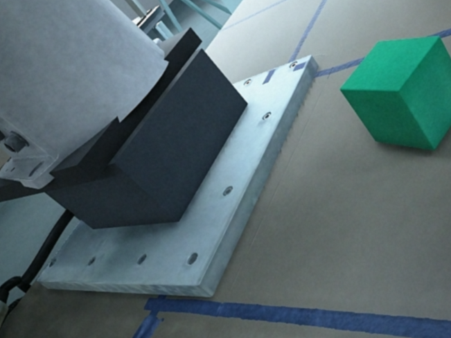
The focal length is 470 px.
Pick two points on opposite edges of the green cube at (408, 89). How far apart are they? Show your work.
Physical size ~ 7.6 cm
Endpoints: (376, 43), (442, 139)
Size in pixels = sqrt((442 - 376)**2 + (139 - 43)**2) = 116 px
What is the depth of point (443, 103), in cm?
28.1
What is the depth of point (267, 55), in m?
0.570
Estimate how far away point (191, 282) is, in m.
0.307
